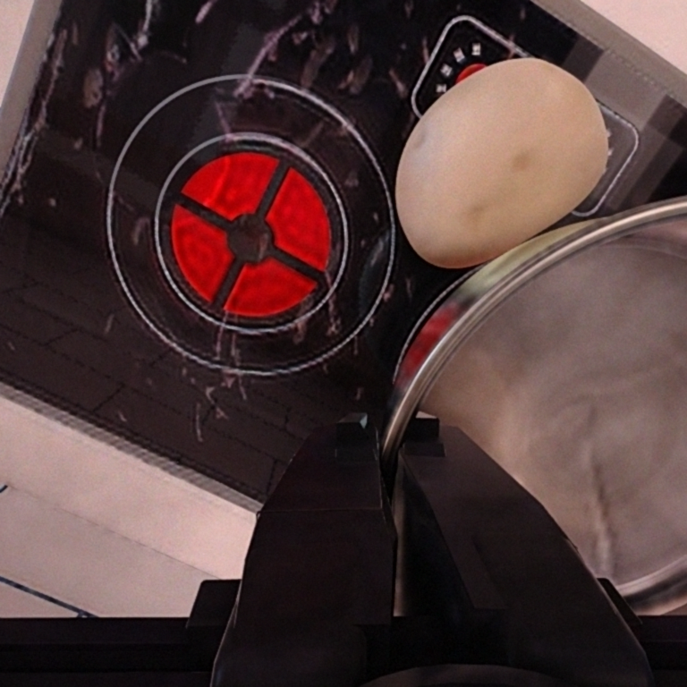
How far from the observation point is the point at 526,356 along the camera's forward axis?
0.324ft

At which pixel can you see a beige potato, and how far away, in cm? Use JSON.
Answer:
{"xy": [490, 161], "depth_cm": 11.2}

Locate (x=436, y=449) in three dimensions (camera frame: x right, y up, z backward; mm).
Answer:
(14, -16, -71)

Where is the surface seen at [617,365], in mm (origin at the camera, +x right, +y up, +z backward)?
(57, -5, -100)

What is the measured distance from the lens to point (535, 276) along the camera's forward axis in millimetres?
66

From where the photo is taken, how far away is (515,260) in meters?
0.08

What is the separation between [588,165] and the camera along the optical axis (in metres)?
0.12

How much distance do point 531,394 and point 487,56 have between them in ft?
0.33

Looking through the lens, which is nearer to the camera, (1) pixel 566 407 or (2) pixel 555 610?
(2) pixel 555 610

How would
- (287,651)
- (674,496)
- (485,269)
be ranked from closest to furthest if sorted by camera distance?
(287,651), (485,269), (674,496)

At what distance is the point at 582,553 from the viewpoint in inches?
4.43

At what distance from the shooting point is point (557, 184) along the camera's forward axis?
0.12m

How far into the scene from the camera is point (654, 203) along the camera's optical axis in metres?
0.06

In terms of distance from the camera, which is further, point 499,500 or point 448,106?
point 448,106

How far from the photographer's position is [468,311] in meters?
0.07

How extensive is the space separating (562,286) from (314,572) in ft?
0.24

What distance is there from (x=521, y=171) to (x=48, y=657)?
12.1cm

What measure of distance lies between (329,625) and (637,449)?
0.302ft
